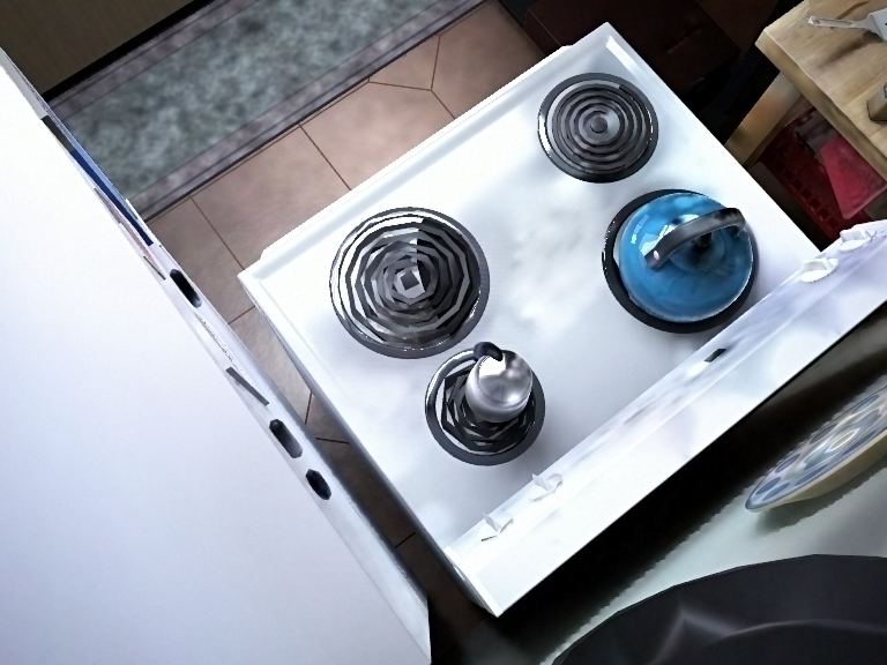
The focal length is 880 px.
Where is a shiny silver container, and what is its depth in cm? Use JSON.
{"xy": [490, 398], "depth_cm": 119.9}
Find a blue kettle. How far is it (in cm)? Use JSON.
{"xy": [663, 297], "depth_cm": 129.0}
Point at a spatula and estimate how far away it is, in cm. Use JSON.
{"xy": [876, 22], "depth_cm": 151.9}
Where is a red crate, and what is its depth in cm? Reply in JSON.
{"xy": [780, 143], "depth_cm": 202.1}
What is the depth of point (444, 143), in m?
1.444
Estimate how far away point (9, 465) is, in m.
0.578
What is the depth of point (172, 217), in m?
2.388
